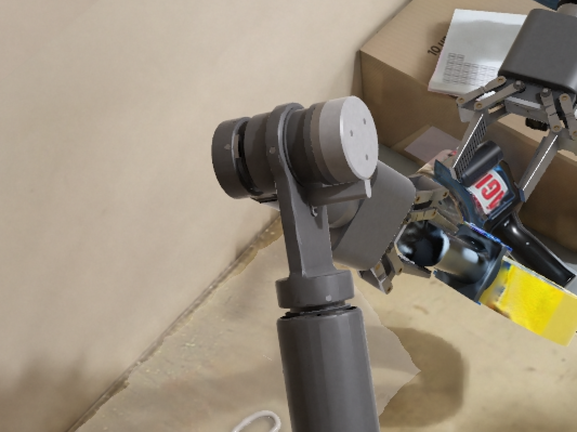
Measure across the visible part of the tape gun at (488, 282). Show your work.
Real size ~ 6.2 cm
Endpoints: (476, 303), (510, 248)
Apparent size = sqrt((510 - 476)**2 + (303 - 248)**2) = 65 px
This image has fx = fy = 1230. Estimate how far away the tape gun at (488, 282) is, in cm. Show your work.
Depth = focal length * real size / apparent size = 1230 * 6.2 / 65 = 117.3 cm
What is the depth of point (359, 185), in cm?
81.0
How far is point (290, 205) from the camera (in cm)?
81.3
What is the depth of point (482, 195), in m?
1.436
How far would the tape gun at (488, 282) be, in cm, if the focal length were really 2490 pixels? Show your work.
Depth = focal length * real size / apparent size = 2490 * 6.2 / 65 = 237.5 cm
